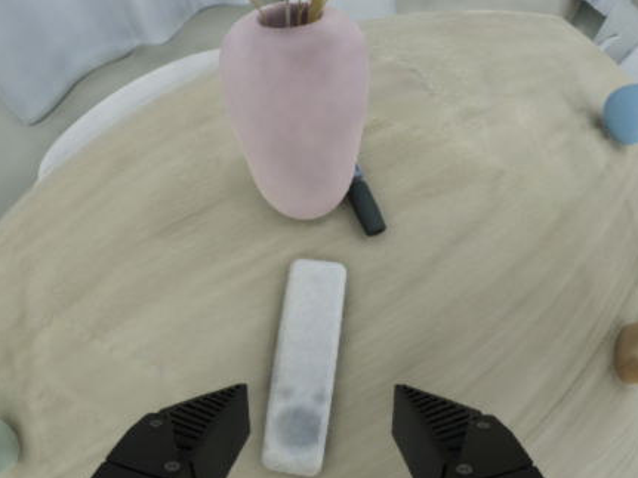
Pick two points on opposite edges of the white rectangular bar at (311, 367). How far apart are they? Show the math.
Real size: about 3.8 cm
Edge pixels: (274, 362), (334, 370)
Size in the image = sqrt((334 - 274)^2 + (370 - 362)^2) = 61 px
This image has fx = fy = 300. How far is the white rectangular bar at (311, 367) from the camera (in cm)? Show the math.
Distance from the camera = focal length * real size / size in the image = 300 * 3.8 / 61 = 18.7 cm
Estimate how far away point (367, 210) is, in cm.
20.8
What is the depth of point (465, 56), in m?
0.316
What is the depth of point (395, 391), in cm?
12.5
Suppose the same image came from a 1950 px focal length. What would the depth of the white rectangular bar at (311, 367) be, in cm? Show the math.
Distance from the camera = focal length * real size / size in the image = 1950 * 3.8 / 61 = 121.5 cm
